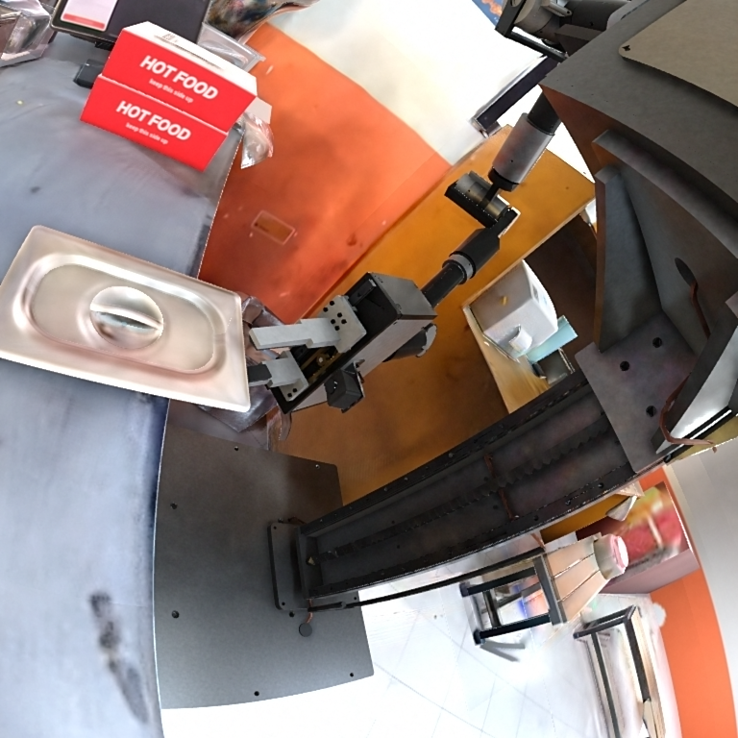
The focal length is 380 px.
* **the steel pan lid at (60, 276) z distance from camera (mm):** 180
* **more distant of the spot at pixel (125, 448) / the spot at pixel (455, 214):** spot at pixel (455, 214)
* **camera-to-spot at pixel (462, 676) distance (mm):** 1143
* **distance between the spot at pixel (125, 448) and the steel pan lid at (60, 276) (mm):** 122
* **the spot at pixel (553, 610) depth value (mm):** 1136
